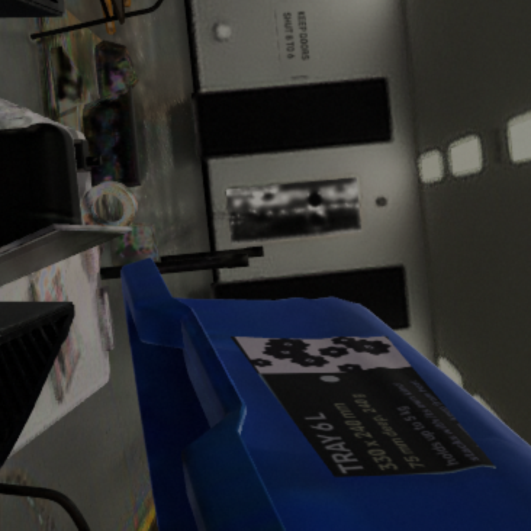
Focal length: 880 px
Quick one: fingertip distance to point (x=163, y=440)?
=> About 15.2 centimetres from point (x=163, y=440).
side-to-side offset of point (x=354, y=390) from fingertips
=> Should be 7.0 centimetres right.
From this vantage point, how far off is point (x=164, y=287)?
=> Its depth is about 24.8 centimetres.
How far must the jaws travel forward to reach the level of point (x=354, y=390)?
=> Around 2.1 centimetres forward.
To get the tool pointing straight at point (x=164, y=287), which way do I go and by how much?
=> Adjust 1.3 centimetres right and 3.5 centimetres down.
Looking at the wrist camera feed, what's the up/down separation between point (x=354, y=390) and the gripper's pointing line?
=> Moving 5.5 centimetres down aligns it.
